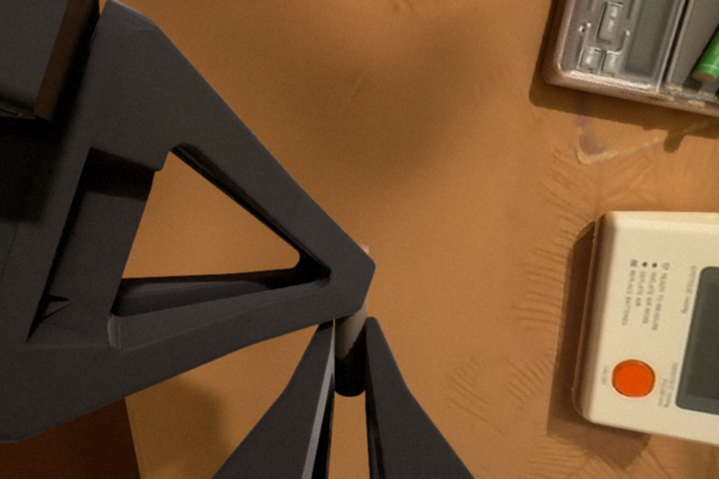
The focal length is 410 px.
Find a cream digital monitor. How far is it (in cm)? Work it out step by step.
Position in the image: (670, 331)
Endpoints: (666, 436), (697, 212)
Apparent size = sqrt((697 - 666)^2 + (436 - 212)^2) = 226 px
Physical size: about 12.7 cm
Depth = focal length * physical size / apparent size = 410 * 12.7 / 226 = 23.0 cm
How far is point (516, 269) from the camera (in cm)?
24.7
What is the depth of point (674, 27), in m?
0.210
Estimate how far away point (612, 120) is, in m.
0.232
